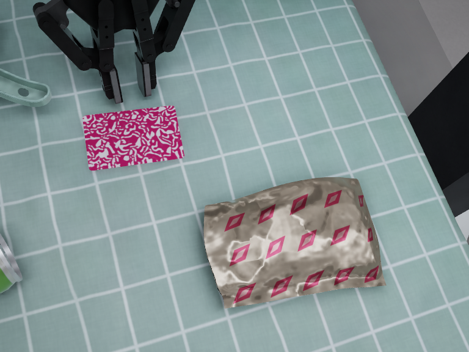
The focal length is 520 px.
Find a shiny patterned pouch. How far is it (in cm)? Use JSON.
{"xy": [273, 234], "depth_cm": 43.0}
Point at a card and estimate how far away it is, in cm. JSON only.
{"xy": [132, 126], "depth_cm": 48.2}
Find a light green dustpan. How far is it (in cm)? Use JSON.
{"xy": [43, 92], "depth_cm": 44.7}
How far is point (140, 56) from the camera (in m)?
0.463
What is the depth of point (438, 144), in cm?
78.7
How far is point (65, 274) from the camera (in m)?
0.425
